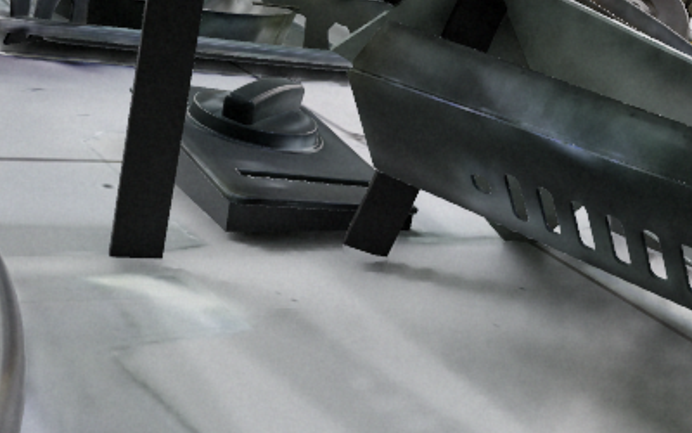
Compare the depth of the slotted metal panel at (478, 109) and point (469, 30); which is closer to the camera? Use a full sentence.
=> Weighing the slotted metal panel at (478, 109) against point (469, 30) for camera distance, the nearer is the slotted metal panel at (478, 109).
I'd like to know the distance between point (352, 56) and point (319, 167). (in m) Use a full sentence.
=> The direct distance between point (352, 56) and point (319, 167) works out to 0.059 m.
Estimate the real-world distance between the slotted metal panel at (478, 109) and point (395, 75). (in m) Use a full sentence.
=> Between the slotted metal panel at (478, 109) and point (395, 75), the distance is 0.028 m.
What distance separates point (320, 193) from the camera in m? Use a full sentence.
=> The estimated depth of point (320, 193) from the camera is 0.371 m.
